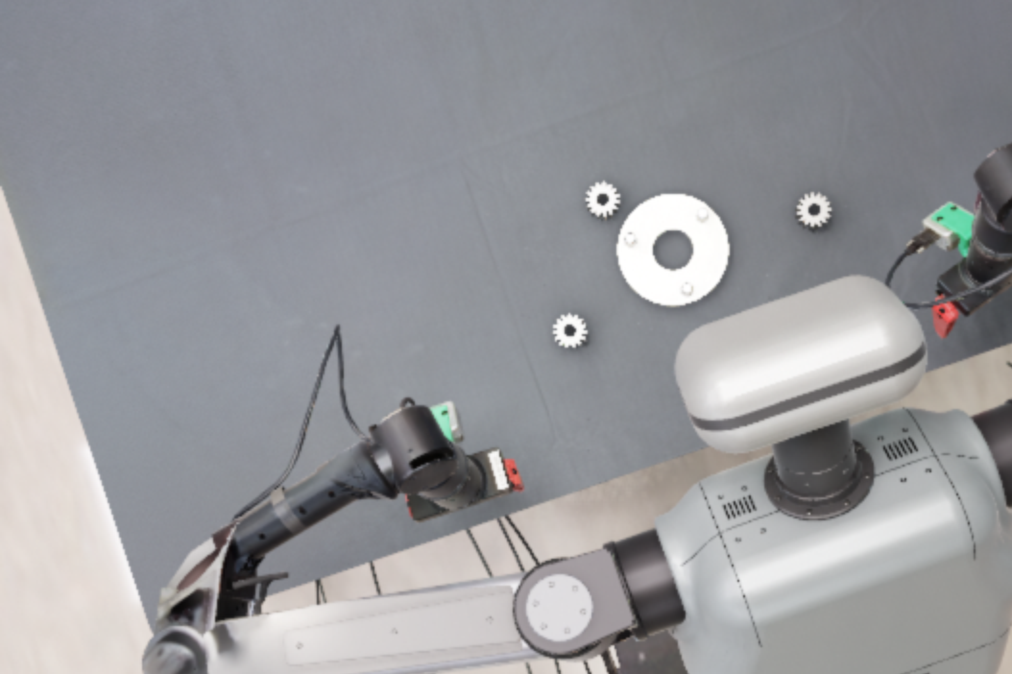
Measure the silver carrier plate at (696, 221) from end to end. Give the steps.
True size ≈ 13.7 cm
Edge pixels: (673, 194), (673, 305)
Apparent size = 305 - 194 = 111 px
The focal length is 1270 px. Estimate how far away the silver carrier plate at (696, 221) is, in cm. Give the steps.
Distance from the camera = focal length · true size / apparent size = 1270 · 13.7 / 111 = 156.7 cm
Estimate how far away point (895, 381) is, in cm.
93.0
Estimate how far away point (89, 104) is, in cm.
159.9
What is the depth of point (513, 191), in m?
1.587
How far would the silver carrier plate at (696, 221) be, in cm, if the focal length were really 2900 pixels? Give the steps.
Distance from the camera = focal length · true size / apparent size = 2900 · 13.7 / 111 = 357.9 cm
